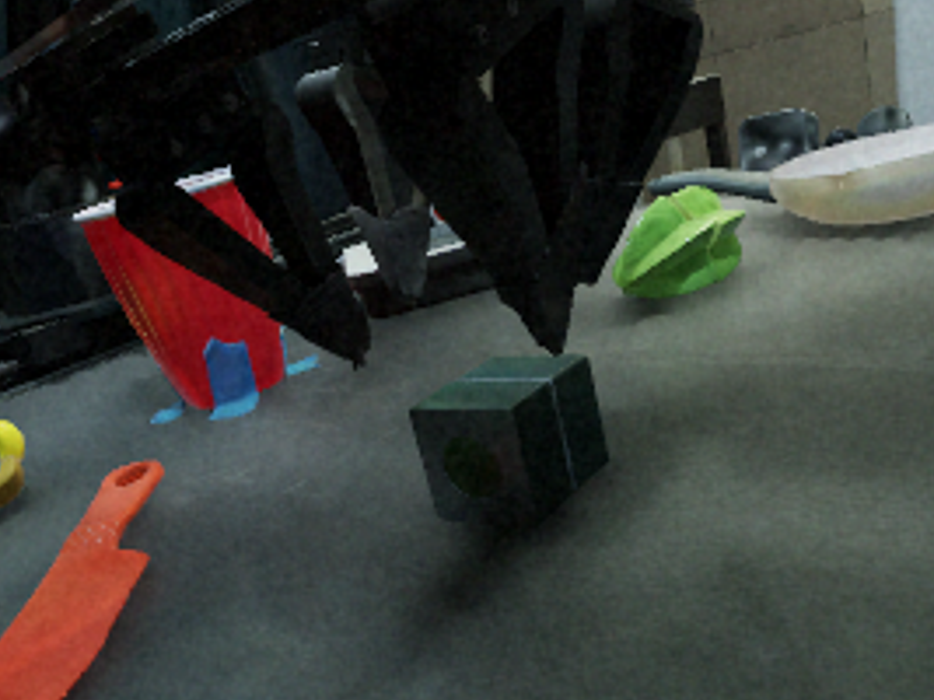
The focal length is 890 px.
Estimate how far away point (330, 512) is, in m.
0.302
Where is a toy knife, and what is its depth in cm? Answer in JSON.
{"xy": [26, 691], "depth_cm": 23.8}
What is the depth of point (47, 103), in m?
0.237
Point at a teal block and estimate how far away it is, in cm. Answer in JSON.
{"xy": [568, 397], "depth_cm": 26.0}
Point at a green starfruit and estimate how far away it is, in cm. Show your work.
Pixel: (645, 260)
Endpoints: (628, 238), (717, 282)
Apparent span = √((717 − 628)² + (282 − 238)²) = 99 px
Physical span ≈ 4.9 cm
Depth = focal length × physical span ÷ apparent span = 890 × 4.9 ÷ 99 = 44.1 cm
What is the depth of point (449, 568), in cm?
24.4
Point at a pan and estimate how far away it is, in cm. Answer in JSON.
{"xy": [834, 180], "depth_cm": 44.4}
